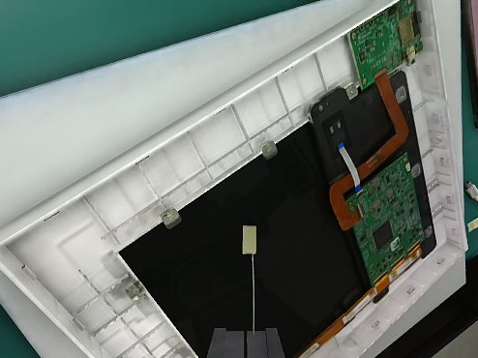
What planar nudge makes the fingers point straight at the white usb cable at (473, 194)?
Right: 24.1 cm, then up: 1.2 cm
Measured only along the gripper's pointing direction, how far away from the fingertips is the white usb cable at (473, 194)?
24.8 cm
